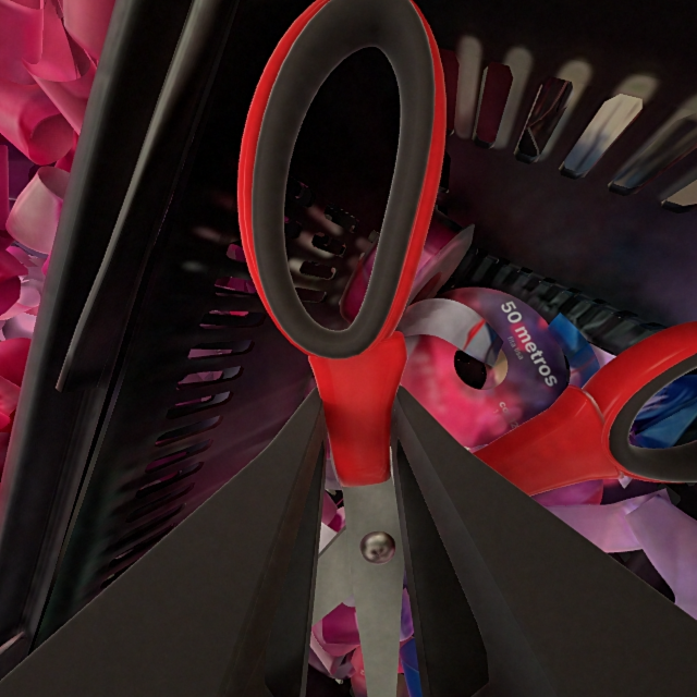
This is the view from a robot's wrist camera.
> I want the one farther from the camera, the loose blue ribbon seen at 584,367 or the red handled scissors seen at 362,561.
loose blue ribbon
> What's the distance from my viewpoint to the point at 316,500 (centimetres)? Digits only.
7.3
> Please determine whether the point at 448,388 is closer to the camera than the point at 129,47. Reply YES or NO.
NO
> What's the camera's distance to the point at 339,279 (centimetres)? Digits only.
19.1
